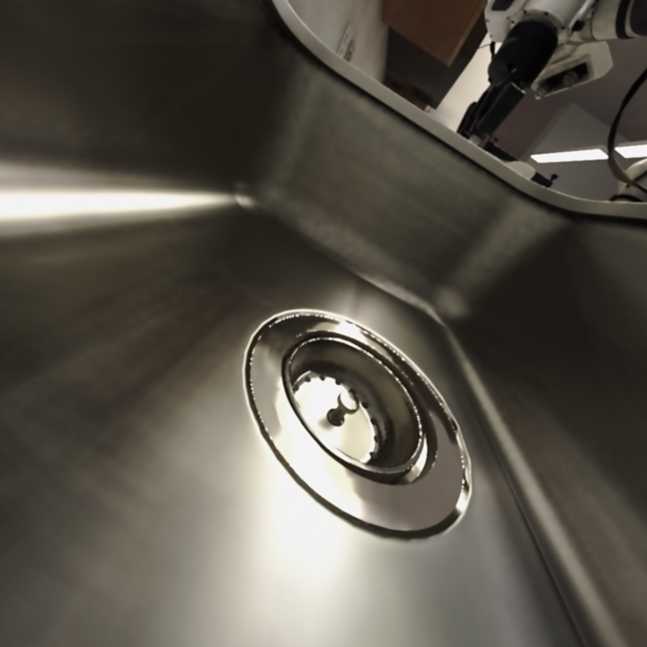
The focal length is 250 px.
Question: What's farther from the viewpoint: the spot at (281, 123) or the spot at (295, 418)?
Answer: the spot at (281, 123)

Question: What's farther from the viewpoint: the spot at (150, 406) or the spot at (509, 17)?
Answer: the spot at (509, 17)

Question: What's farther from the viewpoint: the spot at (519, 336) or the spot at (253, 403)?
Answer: the spot at (519, 336)

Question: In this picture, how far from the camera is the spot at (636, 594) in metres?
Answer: 0.087m

